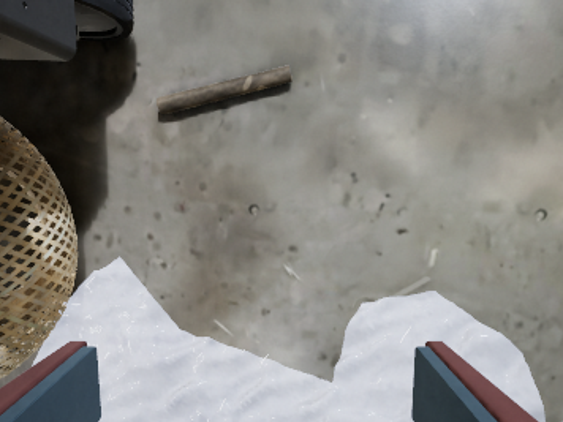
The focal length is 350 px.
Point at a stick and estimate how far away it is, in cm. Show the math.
Position in the image: (282, 71)
Edges: (158, 106), (290, 73)
Apparent size = sqrt((290 - 158)**2 + (106 - 73)**2) = 136 px
Physical size ~ 18.8 cm
Depth = focal length * physical size / apparent size = 350 * 18.8 / 136 = 48.4 cm
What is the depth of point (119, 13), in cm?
39.4
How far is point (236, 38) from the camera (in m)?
0.484
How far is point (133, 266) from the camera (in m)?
0.560
